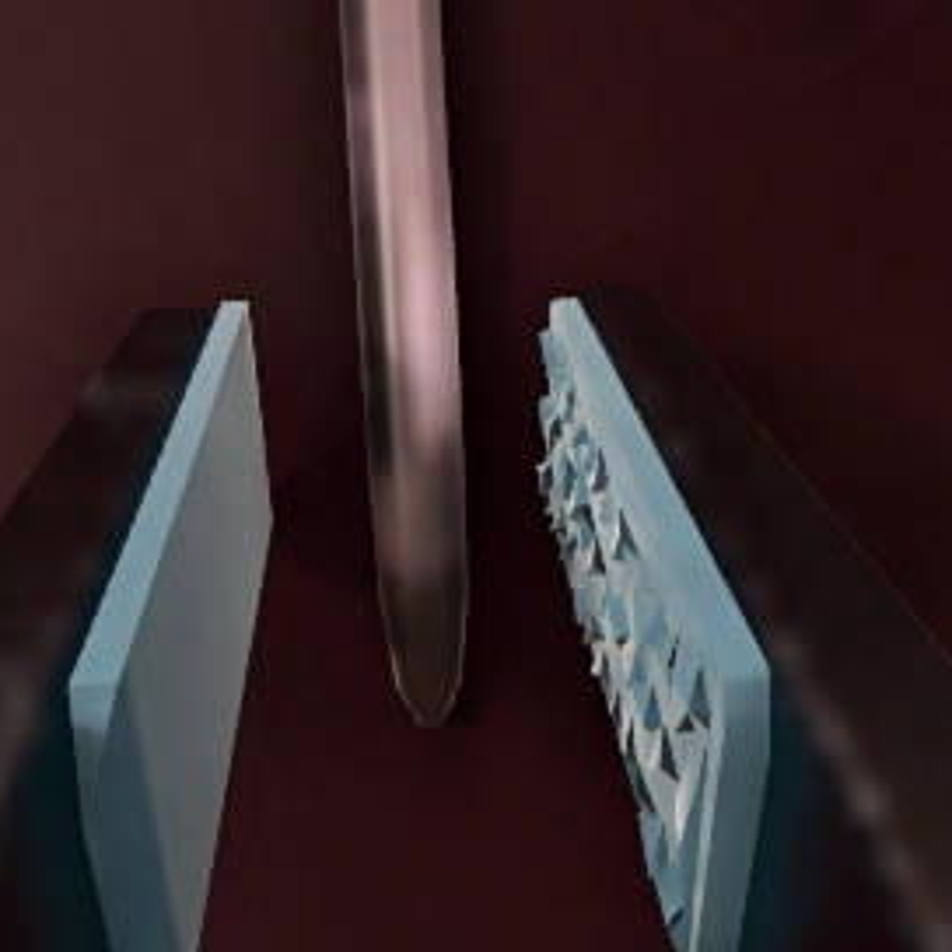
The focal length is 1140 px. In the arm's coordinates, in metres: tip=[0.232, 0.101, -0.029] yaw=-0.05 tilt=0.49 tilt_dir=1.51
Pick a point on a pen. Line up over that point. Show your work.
Pen: at (397, 278)
Spot straight below the gripper: (399, 413)
Offset right in the image ≈ 0.000 m
Offset up in the image ≈ 0.012 m
Image right, in the arm's axes = (cos(yaw), sin(yaw)) = (cos(-0.05), sin(-0.05)) = (0.999, -0.050)
Image up, in the arm's axes = (-sin(yaw), cos(yaw)) = (0.050, 0.999)
Move = offset right * image right + offset up * image up = 0.000 * (0.999, -0.050) + 0.012 * (0.050, 0.999) = (0.001, 0.012) m
Target = tip + move = (0.232, 0.101) + (0.001, 0.012) = (0.233, 0.113) m
Length of the move = sqrt(0.001^2 + 0.012^2) = 0.012 m
Lined up before moving (within 0.02 m)? 0.012 < 0.02, so yes
